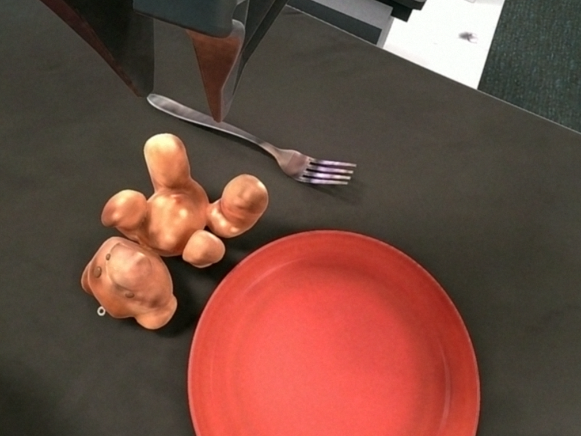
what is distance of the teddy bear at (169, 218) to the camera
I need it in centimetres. Roughly 26.4 centimetres.
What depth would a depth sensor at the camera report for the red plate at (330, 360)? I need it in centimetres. Roughly 28.1 centimetres from the viewpoint.
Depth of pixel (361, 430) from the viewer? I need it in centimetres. It's roughly 26.5 centimetres from the lens.
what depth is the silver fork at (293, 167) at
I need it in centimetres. The depth is 34.4 centimetres.
